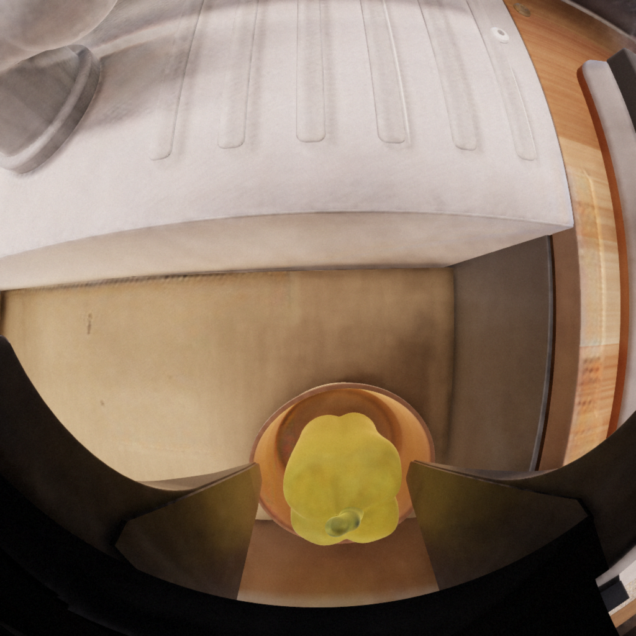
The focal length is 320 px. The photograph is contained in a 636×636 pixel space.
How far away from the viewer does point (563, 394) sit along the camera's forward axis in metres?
0.072

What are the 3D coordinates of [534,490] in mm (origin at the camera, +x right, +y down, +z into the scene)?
(40, 32, 44)

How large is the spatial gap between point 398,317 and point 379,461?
0.077m

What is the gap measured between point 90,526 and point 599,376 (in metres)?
0.115

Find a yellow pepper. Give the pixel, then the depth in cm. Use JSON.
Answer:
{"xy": [332, 476], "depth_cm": 9.9}

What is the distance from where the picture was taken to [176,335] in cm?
16.3

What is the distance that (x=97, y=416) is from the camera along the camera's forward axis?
16.4 centimetres

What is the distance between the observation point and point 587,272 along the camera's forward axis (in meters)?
0.065

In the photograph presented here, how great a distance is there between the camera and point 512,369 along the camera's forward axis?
0.100 metres

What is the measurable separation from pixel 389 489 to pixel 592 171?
123mm

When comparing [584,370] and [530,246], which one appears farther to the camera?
[530,246]

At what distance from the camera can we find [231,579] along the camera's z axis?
69 mm

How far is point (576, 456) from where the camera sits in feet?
0.220

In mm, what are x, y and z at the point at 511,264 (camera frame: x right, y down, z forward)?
(69, -19, 100)

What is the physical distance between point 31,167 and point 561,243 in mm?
160

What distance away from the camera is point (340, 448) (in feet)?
0.355

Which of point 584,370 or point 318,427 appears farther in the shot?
point 318,427

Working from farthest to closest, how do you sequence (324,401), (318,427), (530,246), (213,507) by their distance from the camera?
(324,401)
(318,427)
(530,246)
(213,507)
